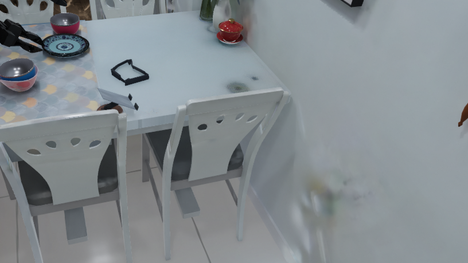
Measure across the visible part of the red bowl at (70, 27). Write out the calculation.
Real size ~ 11.9 cm
Edge pixels: (50, 22), (79, 23)
Size in the image = sqrt((79 - 50)**2 + (23 - 22)**2) = 29 px
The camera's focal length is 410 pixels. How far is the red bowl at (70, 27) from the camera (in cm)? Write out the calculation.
Distance = focal length * real size / size in the image = 410 * 11.9 / 29 = 168.2 cm
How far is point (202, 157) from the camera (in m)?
1.58
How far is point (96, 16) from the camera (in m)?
2.04
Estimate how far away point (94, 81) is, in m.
1.55
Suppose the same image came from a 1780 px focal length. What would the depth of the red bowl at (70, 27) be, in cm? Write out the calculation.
Distance = focal length * real size / size in the image = 1780 * 11.9 / 29 = 730.4 cm
